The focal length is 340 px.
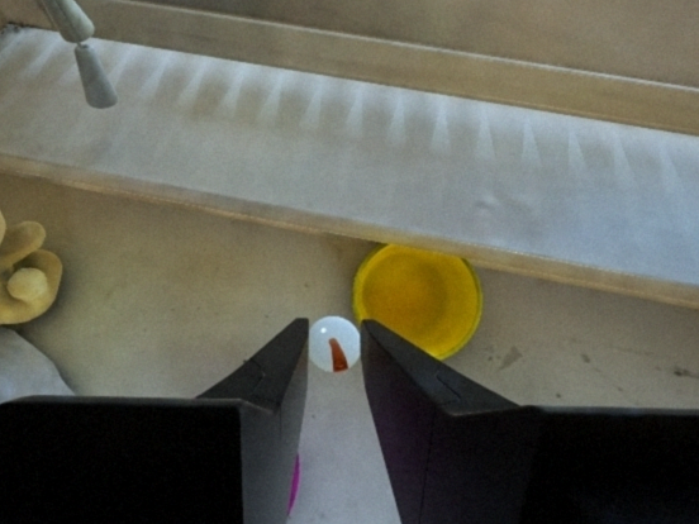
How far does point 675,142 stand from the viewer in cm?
17.9

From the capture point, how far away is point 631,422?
0.04 meters

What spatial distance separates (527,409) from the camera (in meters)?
0.04

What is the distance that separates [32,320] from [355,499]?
192 mm

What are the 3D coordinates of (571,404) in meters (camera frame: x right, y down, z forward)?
(0.111, 0.072, 0.198)

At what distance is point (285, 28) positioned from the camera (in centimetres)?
15.1

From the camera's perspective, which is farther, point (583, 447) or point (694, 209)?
point (694, 209)

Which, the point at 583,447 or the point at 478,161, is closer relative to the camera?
the point at 583,447

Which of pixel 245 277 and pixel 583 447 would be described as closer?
pixel 583 447

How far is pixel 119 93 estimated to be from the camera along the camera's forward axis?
0.15 meters

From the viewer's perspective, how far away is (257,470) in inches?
1.77

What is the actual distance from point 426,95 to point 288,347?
0.481 ft

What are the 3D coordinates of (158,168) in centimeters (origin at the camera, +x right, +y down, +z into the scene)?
(-8.3, -4.0, 13.6)

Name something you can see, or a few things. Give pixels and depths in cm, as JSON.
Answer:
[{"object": "glass bead", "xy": [340, 343], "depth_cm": 10.8}]

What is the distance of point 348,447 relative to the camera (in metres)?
0.17

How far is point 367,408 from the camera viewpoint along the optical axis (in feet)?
0.60

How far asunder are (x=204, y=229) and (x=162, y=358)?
79mm

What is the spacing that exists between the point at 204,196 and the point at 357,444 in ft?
0.45
